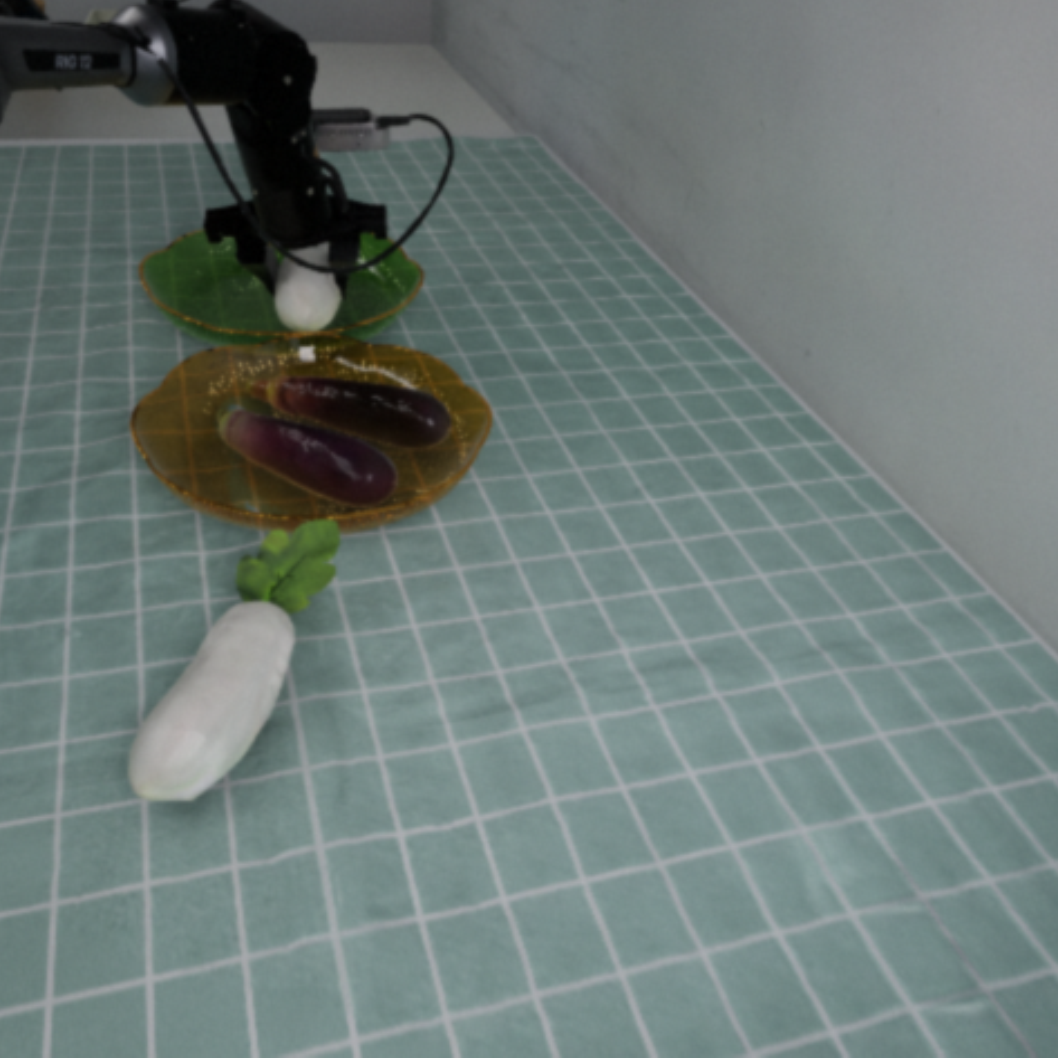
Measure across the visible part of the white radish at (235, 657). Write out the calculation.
True size ≈ 4.6 cm
Edges: (204, 639), (281, 685)
Apparent size = √((281 - 204)² + (685 - 639)²) = 90 px
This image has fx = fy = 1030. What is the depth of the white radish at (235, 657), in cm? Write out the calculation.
Depth = focal length · true size / apparent size = 1030 · 4.6 / 90 = 52.6 cm
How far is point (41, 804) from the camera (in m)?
0.497
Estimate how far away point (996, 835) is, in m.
0.525
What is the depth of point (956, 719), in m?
0.589
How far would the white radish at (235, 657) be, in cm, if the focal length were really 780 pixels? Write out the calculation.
Depth = focal length · true size / apparent size = 780 · 4.6 / 90 = 39.9 cm
